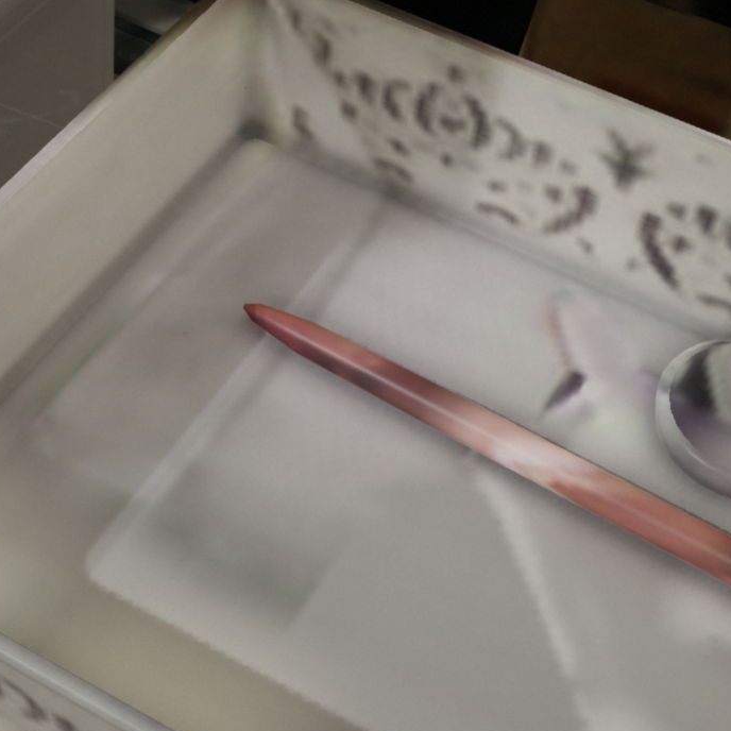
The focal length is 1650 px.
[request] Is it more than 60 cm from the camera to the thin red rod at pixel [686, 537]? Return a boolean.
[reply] False
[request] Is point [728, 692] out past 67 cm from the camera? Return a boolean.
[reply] False
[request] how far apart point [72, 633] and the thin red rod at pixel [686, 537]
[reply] 11.0 cm.
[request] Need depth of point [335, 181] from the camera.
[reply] 36.7 cm.
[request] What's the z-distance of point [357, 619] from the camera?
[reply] 29.0 cm.
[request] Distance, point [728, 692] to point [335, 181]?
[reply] 14.5 cm.
